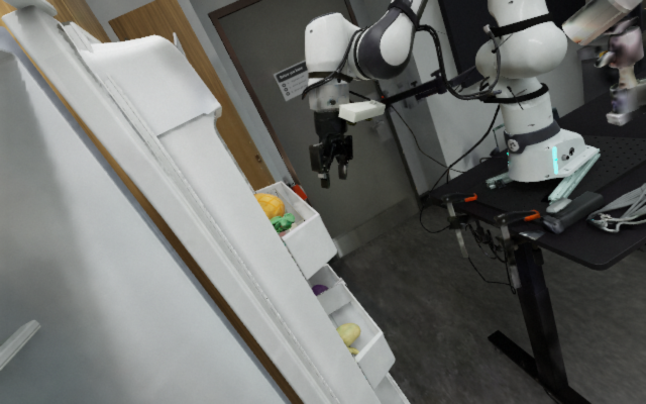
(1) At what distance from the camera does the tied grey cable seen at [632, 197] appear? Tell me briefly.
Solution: Roughly 71.4 centimeters from the viewpoint.
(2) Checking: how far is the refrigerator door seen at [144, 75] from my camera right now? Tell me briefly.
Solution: It's 40.3 centimeters away.
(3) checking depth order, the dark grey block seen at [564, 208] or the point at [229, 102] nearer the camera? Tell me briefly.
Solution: The dark grey block seen at [564, 208], by the look of it.
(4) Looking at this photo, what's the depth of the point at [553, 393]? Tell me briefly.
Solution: It's about 118.8 centimeters away.
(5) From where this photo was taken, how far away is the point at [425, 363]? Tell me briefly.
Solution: Depth: 161.1 centimeters.
